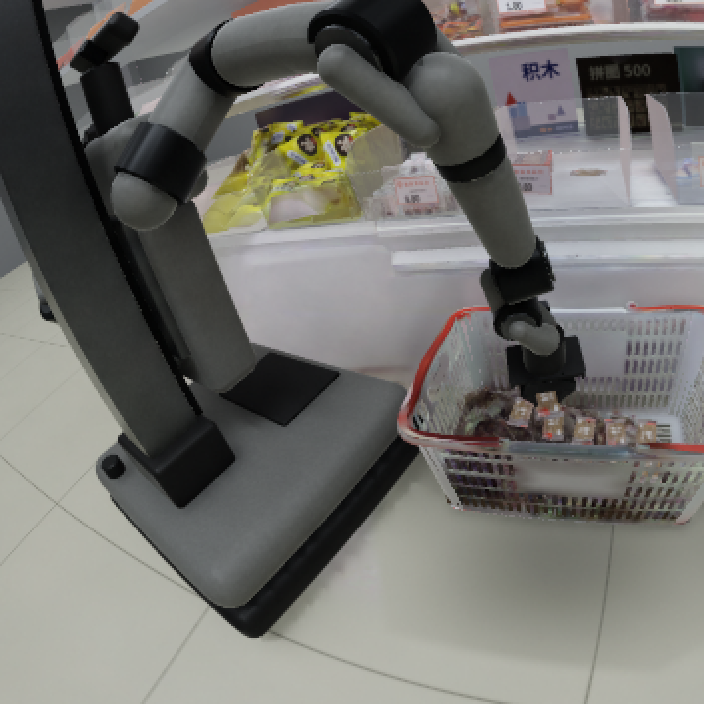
Measure how far the spot at (449, 154) and the yellow bag near (302, 144) are from each other. Answer in cm. A rough figure will do. Tell me briefly.
roughly 71 cm

What's the as-the-crow-flies distance from the spot at (114, 26) to the spot at (336, 198)? Answer in cm. A rough figure will do. Tell me briefly.
51 cm

What depth does the camera see the spot at (114, 26) at? Answer in cm. A rough figure will do. Tell me briefly.
Close to 42 cm.

